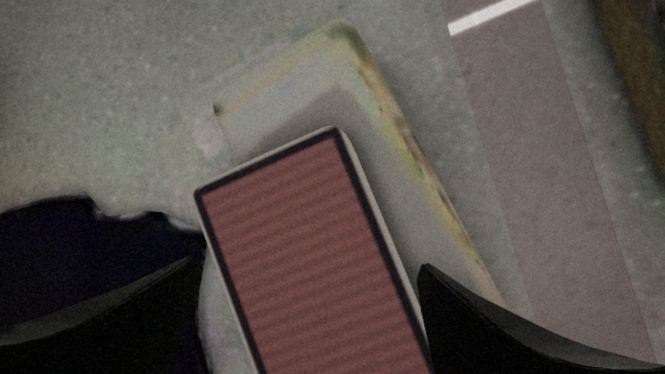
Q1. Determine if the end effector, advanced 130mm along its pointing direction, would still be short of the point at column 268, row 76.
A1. no

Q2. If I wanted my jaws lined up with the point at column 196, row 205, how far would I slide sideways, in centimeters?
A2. About 5.9cm left.

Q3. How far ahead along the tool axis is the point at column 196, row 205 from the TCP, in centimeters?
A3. 4.2cm from the fingertips.

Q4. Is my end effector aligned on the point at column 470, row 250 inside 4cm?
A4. no

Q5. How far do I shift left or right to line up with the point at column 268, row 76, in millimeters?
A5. Around 24mm left.

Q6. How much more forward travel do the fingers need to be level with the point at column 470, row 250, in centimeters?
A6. 1.8cm.

